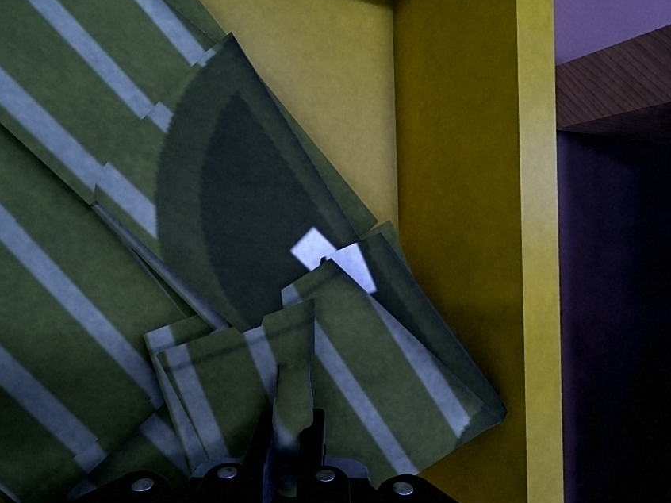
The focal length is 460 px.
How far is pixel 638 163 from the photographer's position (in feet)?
1.15

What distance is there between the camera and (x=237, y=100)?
160 millimetres

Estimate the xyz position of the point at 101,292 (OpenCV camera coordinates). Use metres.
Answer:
(-0.077, 0.013, 0.153)

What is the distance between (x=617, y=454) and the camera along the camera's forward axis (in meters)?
0.34

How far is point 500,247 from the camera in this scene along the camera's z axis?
0.17m

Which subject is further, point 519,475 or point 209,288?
point 519,475

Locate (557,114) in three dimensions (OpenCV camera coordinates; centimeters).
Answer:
(14.2, -8.8, 29.4)

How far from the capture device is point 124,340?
15.6 cm

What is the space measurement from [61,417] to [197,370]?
43 millimetres

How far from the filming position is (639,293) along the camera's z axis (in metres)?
0.35

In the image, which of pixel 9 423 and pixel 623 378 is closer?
pixel 9 423

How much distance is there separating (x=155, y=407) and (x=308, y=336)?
0.193 feet

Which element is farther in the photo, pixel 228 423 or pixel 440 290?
pixel 440 290

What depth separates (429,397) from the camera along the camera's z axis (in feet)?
0.55

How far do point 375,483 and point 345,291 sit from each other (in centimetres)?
7.3

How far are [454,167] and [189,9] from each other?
11.7 cm

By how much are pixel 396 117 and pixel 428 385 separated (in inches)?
5.02

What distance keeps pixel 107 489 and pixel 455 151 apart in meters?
0.16

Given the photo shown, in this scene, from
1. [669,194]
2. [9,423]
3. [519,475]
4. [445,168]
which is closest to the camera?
[9,423]

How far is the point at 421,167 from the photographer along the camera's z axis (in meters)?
0.21

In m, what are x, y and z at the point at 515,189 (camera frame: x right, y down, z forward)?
(0.066, -0.023, 0.168)

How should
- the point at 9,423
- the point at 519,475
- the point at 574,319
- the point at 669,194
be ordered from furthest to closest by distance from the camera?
1. the point at 669,194
2. the point at 574,319
3. the point at 519,475
4. the point at 9,423

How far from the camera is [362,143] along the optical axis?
0.709 ft
